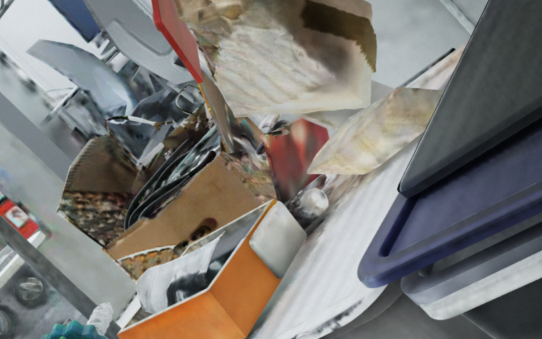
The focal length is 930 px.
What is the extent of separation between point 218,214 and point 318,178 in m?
0.865

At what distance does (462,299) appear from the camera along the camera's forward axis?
54.5 centimetres

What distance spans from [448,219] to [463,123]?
10.2cm

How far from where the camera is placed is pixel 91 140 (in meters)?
2.107

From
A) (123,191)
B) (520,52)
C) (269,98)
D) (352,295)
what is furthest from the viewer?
(123,191)

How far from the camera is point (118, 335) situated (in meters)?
0.822

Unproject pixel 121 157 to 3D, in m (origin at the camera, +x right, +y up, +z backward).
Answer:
(-0.344, 0.028, -2.147)

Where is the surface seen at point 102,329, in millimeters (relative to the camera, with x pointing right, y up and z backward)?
(-240, -228, -1329)

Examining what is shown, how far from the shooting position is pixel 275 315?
755mm

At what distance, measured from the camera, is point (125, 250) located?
1.857 m

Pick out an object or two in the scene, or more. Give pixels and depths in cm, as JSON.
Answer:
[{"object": "orange box", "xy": [165, 299], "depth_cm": 83.2}]

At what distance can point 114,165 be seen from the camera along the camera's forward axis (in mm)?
2100

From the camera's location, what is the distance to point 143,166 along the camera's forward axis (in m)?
2.164

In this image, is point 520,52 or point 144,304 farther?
point 144,304

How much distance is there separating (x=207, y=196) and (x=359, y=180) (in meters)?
0.937

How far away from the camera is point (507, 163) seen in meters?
0.573

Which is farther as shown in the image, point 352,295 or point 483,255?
point 352,295

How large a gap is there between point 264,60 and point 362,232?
0.178 m
